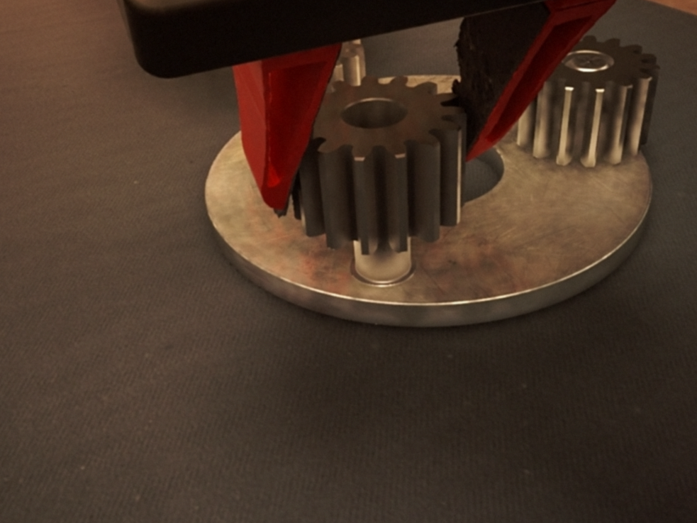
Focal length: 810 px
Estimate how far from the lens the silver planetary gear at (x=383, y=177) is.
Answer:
~0.179 m
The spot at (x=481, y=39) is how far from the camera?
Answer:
~0.169 m
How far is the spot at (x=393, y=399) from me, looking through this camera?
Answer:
~0.186 m
